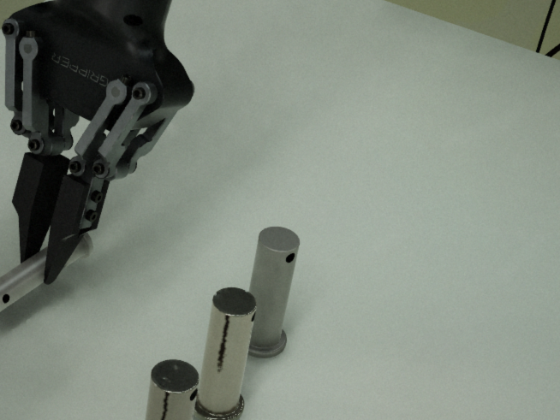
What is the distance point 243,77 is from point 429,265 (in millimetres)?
211

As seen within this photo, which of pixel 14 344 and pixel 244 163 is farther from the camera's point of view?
pixel 244 163

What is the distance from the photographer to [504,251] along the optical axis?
0.727 metres

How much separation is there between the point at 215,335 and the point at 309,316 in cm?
10.8

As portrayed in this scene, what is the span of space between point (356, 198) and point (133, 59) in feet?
0.744

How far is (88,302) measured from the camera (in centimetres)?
63.5

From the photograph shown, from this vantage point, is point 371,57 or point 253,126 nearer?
point 253,126

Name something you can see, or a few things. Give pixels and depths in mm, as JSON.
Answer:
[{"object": "silver metal pin", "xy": [224, 347], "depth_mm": 555}, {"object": "thick pin", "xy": [270, 274], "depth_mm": 594}]

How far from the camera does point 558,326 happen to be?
0.678 meters

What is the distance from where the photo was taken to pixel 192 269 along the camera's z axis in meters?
0.670

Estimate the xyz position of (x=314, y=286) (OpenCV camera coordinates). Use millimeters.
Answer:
(18, 41, 673)

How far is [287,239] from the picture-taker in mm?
594

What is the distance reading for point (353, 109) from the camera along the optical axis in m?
0.831

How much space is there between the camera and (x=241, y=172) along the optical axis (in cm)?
75.1

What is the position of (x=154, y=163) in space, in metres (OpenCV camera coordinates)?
(-0.074, -0.027, 0.744)

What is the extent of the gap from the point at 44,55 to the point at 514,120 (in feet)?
1.244

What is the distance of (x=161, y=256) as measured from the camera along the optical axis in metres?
0.675
